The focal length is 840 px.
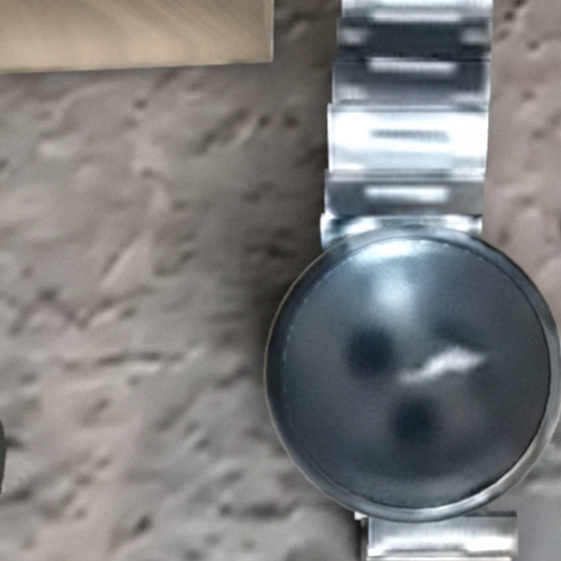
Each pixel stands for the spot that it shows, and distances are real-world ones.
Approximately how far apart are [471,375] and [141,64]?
0.081 meters

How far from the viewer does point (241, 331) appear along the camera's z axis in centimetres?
14.0

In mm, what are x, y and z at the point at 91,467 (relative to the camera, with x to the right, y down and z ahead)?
(-30, 30, 136)

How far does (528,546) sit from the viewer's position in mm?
124

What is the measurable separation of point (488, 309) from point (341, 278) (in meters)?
0.022

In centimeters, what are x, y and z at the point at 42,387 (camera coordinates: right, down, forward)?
(-3.8, 1.8, 14.1)

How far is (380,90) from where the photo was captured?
0.116 meters

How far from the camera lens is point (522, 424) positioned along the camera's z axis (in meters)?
0.115

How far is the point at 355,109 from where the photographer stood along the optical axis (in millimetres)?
117

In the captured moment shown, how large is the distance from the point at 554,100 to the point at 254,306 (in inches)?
2.52

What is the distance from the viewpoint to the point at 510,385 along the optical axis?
0.380 feet

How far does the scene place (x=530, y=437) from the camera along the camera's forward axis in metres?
0.115

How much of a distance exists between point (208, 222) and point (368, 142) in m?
0.038

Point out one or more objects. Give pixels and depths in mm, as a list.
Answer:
- wristwatch (424, 378): 118 mm

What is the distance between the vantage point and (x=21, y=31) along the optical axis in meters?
0.145

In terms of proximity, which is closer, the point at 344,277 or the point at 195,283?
the point at 344,277
